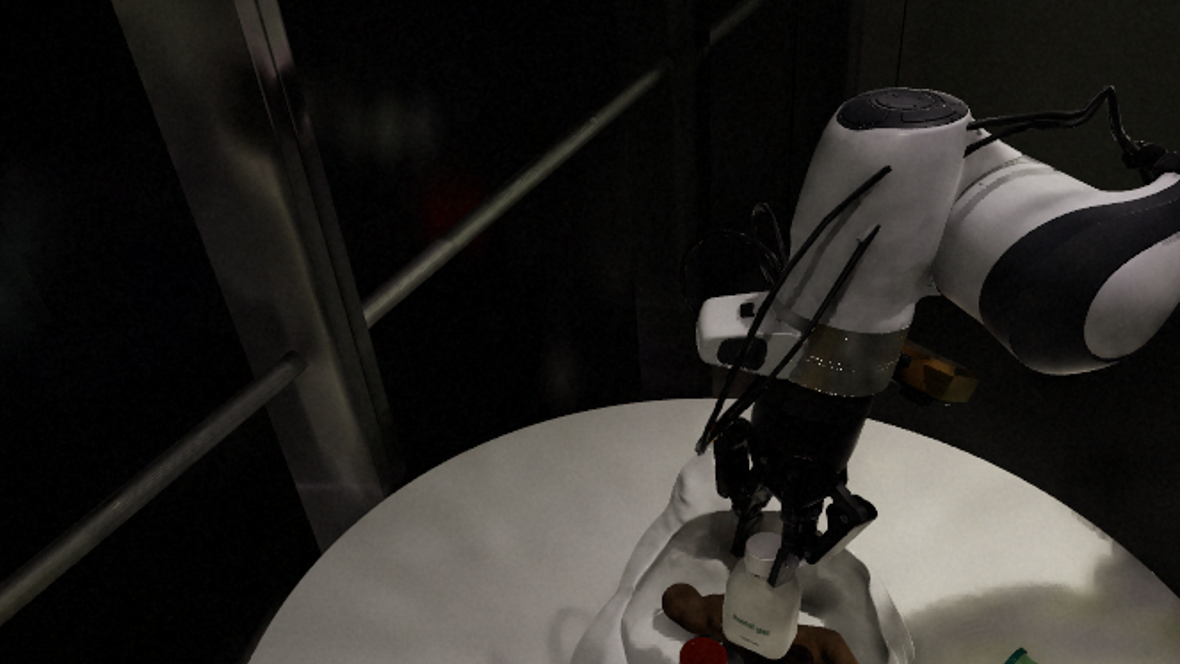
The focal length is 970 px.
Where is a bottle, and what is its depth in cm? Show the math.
Position in the image: (773, 623)
Opposite edges: (724, 599), (796, 621)
Size in the image = sqrt((796 - 724)^2 + (621 - 599)^2) = 75 px
Real size ≈ 5.9 cm
Depth = focal length * real size / size in the image = 970 * 5.9 / 75 = 76.3 cm
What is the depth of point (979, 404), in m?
2.32
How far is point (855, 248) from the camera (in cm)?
57.3
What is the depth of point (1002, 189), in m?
0.57
